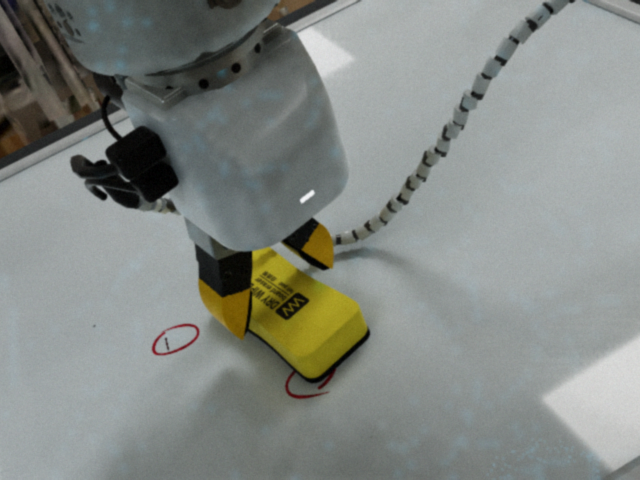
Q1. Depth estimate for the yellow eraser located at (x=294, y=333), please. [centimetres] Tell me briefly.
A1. The depth of the yellow eraser located at (x=294, y=333) is 45.5 cm.

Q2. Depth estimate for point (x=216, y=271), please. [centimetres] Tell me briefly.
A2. The depth of point (x=216, y=271) is 42.8 cm.

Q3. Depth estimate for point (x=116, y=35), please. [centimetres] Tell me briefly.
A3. The depth of point (x=116, y=35) is 28.3 cm.

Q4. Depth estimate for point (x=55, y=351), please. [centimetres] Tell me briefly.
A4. The depth of point (x=55, y=351) is 54.4 cm.

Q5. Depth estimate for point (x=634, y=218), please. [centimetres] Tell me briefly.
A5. The depth of point (x=634, y=218) is 47.7 cm.

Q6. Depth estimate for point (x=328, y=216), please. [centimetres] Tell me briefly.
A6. The depth of point (x=328, y=216) is 56.5 cm.

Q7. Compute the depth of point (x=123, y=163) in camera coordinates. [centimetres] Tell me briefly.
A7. Seen from the camera, point (x=123, y=163) lies at a depth of 32.0 cm.

